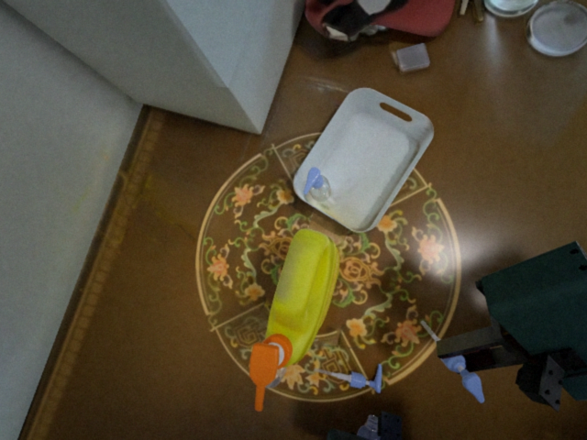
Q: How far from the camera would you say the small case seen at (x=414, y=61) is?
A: 537 millimetres.
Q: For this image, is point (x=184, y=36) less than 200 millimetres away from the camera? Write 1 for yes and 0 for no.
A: 0
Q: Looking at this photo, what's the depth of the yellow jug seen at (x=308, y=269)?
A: 297 millimetres.
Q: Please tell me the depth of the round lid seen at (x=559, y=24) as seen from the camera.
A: 507 millimetres.
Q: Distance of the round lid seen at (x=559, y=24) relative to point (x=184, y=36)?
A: 587 millimetres.
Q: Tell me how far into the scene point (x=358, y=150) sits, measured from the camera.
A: 540 millimetres.
